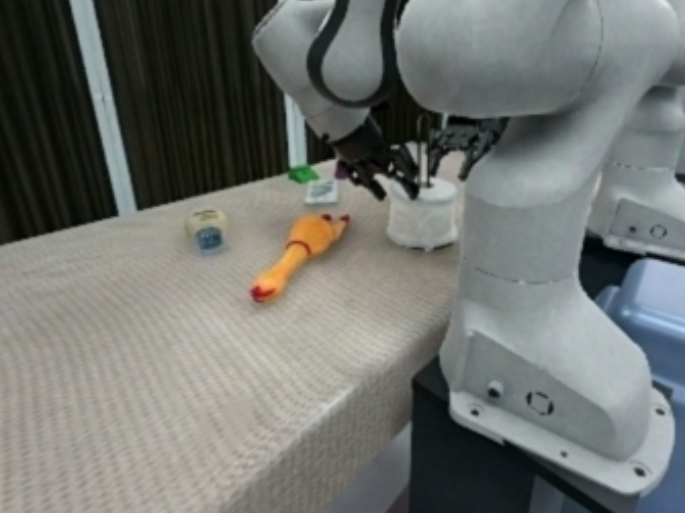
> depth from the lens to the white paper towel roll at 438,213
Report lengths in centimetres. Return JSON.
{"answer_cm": 69.4}
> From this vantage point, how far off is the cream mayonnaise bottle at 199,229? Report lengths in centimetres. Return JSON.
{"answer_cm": 74.9}
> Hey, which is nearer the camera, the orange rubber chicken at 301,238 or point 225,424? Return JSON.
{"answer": "point 225,424"}
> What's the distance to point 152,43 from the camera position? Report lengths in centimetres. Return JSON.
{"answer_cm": 106.3}
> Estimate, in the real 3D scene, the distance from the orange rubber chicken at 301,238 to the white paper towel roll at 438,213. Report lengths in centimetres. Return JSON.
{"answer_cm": 24.2}
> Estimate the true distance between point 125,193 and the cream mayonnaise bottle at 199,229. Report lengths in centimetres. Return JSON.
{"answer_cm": 54.4}
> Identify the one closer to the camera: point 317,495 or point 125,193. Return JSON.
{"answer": "point 317,495"}
